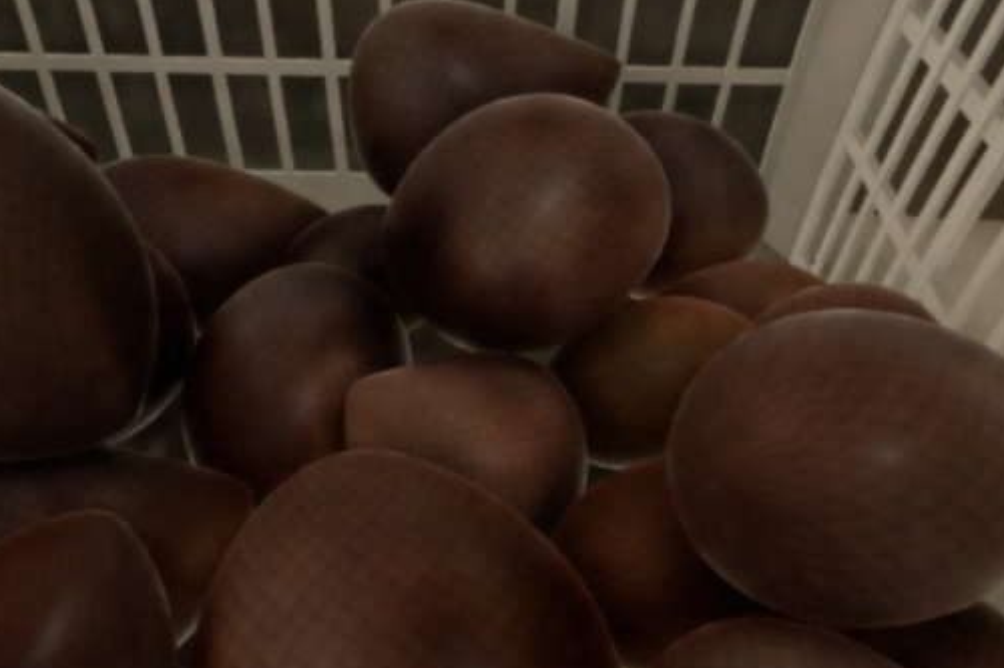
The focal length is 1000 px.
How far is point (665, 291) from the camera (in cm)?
23.3
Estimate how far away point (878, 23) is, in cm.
23.9
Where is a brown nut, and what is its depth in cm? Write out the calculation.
Pixel: (531, 171)
Edge pixels: (425, 322), (626, 122)
Span in pixels = √((626 - 425)² + (322 - 122)²) = 284 px
True span ≈ 5.5 cm
Distance = focal length × true span / span in pixels = 1000 × 5.5 / 284 = 19.4 cm
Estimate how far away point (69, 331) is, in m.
0.141
